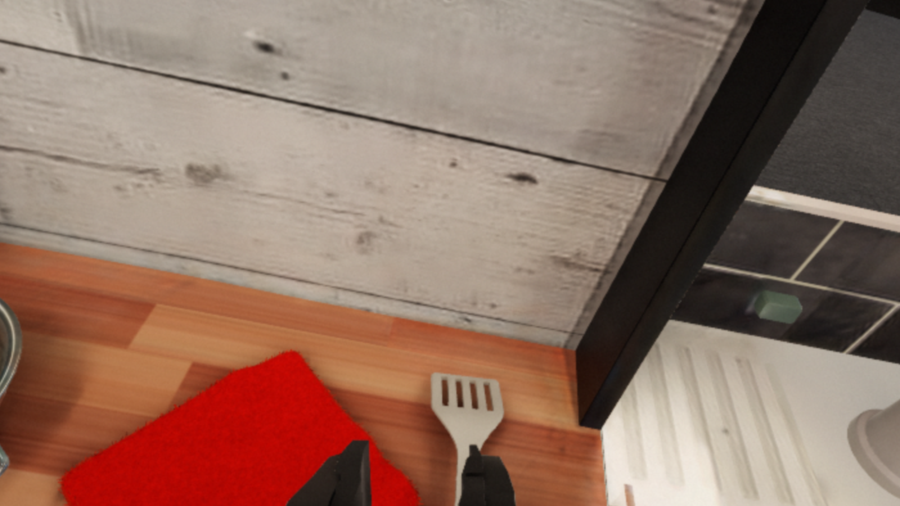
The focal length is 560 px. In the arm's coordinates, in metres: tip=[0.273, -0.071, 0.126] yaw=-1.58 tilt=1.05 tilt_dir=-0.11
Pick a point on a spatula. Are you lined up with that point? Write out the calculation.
Spatula: pixel (462, 430)
Where the gripper would land, going straight down: below the image
Gap right in the image ≈ 0.023 m
Gap up in the image ≈ 0.042 m
Image right, in the arm's axes = (cos(yaw), sin(yaw)) = (cos(-1.58), sin(-1.58)) = (-0.009, -1.000)
Image up, in the arm's axes = (-sin(yaw), cos(yaw)) = (1.000, -0.009)
Move = gap right × image right + gap up × image up = 0.023 × (-0.009, -1.000) + 0.042 × (1.000, -0.009) = (0.042, -0.023) m
New position = tip + move = (0.273, -0.071) + (0.042, -0.023) = (0.315, -0.094) m
Length of the move = √(0.042² + (-0.023)²) = 0.048 m
Lined up (within 0.02 m)? 0.048 ≥ 0.02, so no
